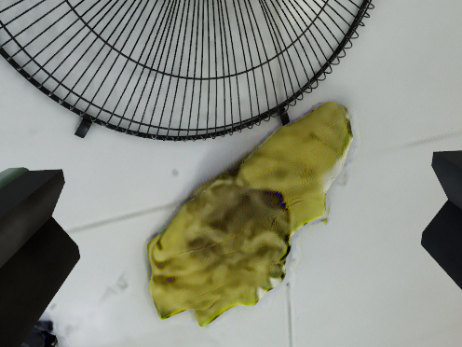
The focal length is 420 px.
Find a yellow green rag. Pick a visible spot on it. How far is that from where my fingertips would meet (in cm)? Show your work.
Where the fingertips would meet: at (244, 185), depth ≈ 10.3 cm
Yellow green rag: at (223, 255), depth ≈ 51.2 cm
Ahead = object depth − fingertip depth = 51.2 − 10.3 = 40.9 cm
Right of the fingertips ≈ -0.7 cm
Down from the fingertips ≈ 7.2 cm
Total distance = √(ahead² + right² + down²) = √(40.9² + (-0.7)² + 7.2²) = 41.5 cm
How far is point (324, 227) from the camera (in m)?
0.573
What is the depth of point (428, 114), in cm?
54.9
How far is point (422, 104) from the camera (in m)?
0.538
